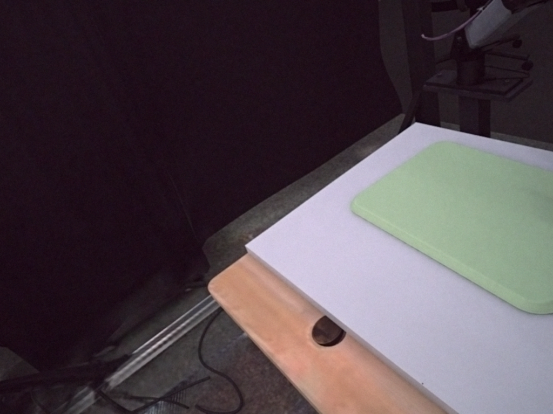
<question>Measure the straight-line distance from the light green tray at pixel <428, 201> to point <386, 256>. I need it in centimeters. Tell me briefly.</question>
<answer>roughly 13.4 centimetres</answer>
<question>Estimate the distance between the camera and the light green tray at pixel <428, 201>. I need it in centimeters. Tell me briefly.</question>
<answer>I'd estimate 70.0 centimetres.</answer>
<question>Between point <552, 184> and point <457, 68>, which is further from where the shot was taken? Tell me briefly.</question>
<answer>The farther one is point <457, 68>.</answer>
